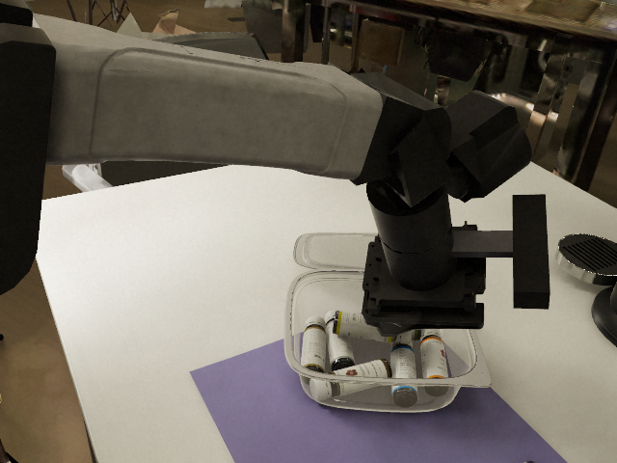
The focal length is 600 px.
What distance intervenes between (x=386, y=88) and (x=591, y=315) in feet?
1.528

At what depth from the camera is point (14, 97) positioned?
23.5 cm

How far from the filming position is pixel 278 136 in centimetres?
32.9

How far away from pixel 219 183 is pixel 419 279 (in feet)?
1.660

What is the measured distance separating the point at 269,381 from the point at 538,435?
254 millimetres

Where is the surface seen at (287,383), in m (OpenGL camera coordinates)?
(-0.020, -0.148, -0.585)

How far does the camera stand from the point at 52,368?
5.113ft

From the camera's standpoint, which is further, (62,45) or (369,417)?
(369,417)

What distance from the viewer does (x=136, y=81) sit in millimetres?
274

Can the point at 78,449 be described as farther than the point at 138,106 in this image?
Yes

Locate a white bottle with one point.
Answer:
(437, 368)

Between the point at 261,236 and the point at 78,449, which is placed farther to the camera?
the point at 78,449

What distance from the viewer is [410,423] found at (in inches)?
21.73

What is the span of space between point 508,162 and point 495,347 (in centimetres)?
28.2

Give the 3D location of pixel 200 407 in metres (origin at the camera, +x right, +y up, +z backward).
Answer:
(-0.101, -0.163, -0.556)

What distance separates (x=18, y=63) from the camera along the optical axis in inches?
9.02

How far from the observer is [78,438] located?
1.386 meters

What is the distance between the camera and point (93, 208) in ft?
2.742
